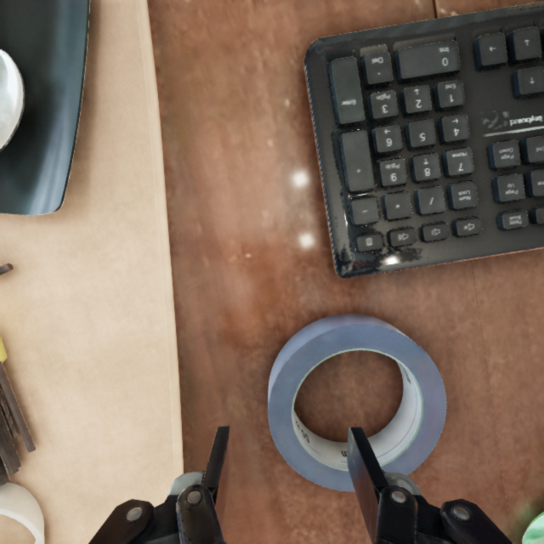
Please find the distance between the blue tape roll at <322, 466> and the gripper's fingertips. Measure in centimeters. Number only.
6.1

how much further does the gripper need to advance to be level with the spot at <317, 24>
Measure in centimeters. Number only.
7.0

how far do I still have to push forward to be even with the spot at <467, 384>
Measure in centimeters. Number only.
6.3

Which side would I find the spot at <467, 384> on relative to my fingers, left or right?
right

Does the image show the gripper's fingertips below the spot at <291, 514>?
no

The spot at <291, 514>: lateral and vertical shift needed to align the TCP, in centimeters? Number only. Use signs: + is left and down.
(-0.6, 10.5)

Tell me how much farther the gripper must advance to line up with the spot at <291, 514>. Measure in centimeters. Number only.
5.9

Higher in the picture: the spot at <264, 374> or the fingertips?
the spot at <264, 374>

